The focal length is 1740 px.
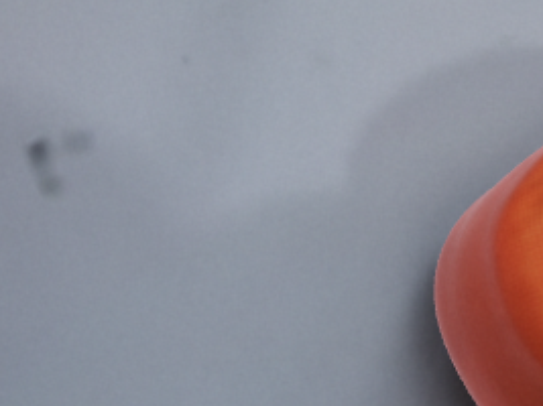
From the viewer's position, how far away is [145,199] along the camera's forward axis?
0.282m

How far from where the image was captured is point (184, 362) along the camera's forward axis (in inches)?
10.91

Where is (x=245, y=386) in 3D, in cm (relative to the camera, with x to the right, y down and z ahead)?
(-0.4, 2.9, 27.6)

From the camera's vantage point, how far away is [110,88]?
0.935 feet

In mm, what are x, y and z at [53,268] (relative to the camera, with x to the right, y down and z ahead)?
(-34, 11, 281)

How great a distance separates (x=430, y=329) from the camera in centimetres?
27.5

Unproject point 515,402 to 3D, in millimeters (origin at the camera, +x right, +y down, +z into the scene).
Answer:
(34, 28, 239)

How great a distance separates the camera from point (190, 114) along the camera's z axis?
0.283 meters

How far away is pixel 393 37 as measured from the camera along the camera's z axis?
0.927ft

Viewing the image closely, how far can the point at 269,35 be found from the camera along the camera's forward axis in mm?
284

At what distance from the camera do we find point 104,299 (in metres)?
0.280

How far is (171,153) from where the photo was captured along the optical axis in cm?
28.3
